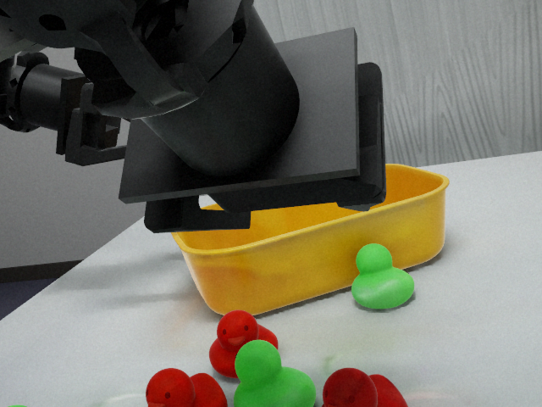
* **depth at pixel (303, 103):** 245 millimetres.
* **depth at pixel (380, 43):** 889 millimetres.
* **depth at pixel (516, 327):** 406 millimetres.
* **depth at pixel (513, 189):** 687 millimetres.
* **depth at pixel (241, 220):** 339 millimetres.
